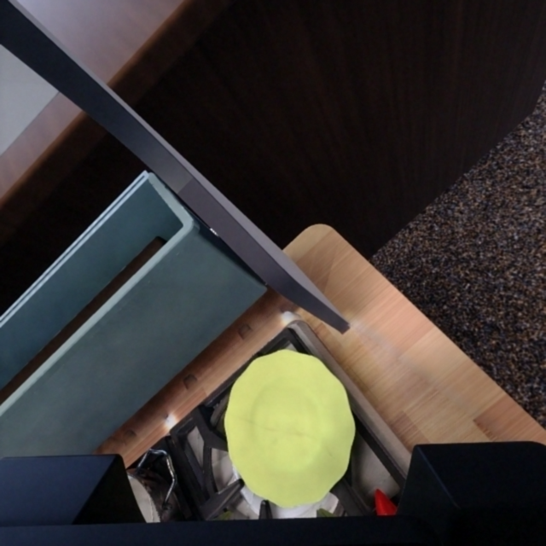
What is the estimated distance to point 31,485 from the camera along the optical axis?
1.69 inches

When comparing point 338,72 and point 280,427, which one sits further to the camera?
point 338,72

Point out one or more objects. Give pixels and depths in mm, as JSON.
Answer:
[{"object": "yellow green plate", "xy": [299, 426], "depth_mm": 233}]

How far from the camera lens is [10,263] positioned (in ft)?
1.029

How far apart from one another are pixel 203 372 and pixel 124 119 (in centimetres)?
24.1

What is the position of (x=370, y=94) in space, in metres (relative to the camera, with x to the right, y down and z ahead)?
(0.123, -0.225, 0.432)

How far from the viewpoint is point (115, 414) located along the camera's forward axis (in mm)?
252

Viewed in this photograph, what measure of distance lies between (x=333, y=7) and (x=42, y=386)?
0.382 meters

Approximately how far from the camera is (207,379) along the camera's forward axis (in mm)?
311

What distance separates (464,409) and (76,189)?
1.148 ft

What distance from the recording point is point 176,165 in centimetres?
13.9

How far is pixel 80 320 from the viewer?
198 mm

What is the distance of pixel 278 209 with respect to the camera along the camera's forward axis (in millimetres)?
488

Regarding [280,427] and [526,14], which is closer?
[280,427]

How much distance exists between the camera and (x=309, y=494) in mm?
215

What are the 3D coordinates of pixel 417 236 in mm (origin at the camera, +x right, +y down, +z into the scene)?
(338, -85, 800)

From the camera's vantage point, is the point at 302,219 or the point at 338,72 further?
the point at 302,219

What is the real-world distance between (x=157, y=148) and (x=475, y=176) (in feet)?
2.783
